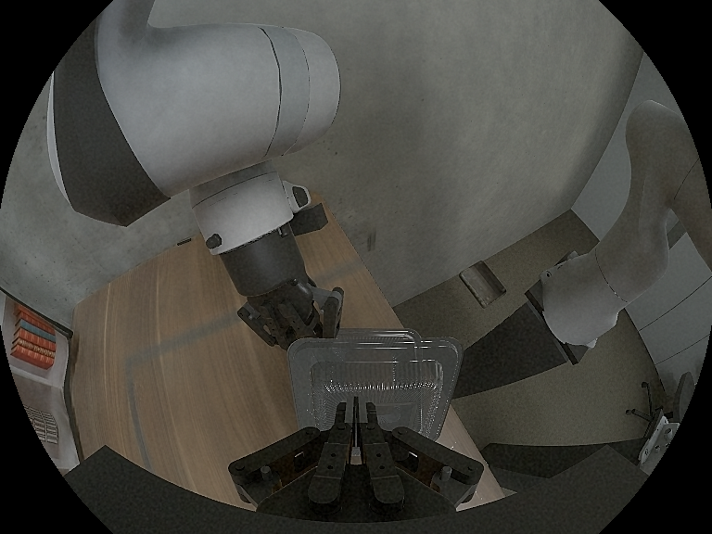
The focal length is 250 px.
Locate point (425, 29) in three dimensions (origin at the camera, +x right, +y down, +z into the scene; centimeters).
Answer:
(13.2, -45.5, 30.7)

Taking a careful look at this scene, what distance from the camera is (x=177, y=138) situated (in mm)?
71

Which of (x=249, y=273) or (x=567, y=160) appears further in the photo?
(x=567, y=160)

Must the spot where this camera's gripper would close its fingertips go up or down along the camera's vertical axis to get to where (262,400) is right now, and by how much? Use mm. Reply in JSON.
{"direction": "down", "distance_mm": 75}

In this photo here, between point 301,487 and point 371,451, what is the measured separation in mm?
39

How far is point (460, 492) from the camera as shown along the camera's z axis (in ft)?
0.241

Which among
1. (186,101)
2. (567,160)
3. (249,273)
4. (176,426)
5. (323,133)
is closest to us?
(186,101)

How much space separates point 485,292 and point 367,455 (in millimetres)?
392

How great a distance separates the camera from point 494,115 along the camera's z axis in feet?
1.814

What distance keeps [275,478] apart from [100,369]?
20.28 inches

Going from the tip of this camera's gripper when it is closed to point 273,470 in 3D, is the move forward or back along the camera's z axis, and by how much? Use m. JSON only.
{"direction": "back", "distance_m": 0.073}

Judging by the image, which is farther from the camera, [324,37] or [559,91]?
[559,91]

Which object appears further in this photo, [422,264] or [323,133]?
[422,264]

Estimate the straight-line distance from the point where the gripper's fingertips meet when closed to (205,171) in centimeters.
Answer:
18.1

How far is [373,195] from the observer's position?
0.617 meters

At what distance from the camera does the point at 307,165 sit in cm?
46.7

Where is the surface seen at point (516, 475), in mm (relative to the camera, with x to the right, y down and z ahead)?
(542, 701, 498)

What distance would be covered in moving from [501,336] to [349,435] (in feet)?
1.556

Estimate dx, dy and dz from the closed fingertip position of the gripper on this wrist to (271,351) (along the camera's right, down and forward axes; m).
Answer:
(-0.122, 0.015, 0.166)

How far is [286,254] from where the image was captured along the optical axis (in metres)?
0.212

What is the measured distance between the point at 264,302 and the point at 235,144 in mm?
175

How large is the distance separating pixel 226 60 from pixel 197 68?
14 mm

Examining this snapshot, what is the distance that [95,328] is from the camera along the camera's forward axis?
319 mm

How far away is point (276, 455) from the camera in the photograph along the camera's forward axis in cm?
9.6

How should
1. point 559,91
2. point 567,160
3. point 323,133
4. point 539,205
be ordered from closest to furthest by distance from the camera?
point 323,133 < point 559,91 < point 567,160 < point 539,205

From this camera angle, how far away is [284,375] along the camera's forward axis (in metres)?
0.310

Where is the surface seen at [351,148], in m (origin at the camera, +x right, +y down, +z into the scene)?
(-0.009, -0.248, 0.481)
